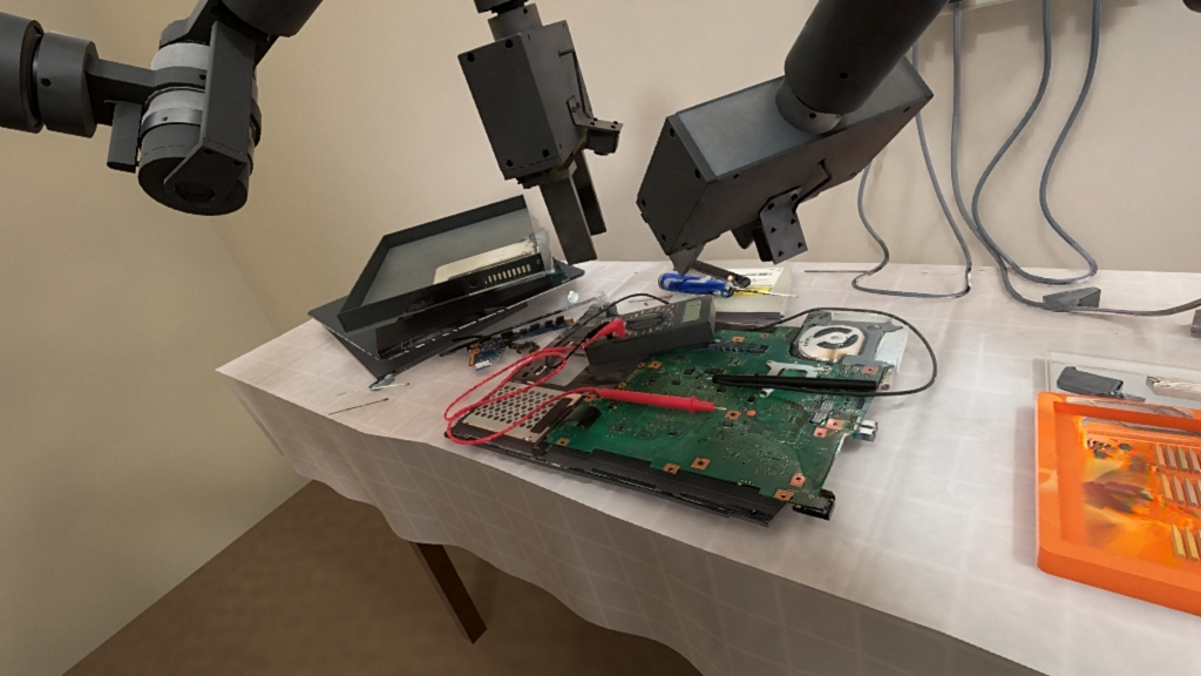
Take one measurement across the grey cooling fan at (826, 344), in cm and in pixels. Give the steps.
Real size ≈ 4.9 cm
Edges: (799, 344), (862, 344)
Size in pixels = 862 - 799 = 63 px
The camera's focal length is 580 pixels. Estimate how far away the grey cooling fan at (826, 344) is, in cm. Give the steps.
Depth = focal length × real size / size in pixels = 580 × 4.9 / 63 = 45.1 cm
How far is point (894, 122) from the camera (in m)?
0.339
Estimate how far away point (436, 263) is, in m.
0.768
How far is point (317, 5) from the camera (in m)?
0.421
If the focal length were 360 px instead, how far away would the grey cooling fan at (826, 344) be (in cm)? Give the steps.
Depth = focal length × real size / size in pixels = 360 × 4.9 / 63 = 28.0 cm
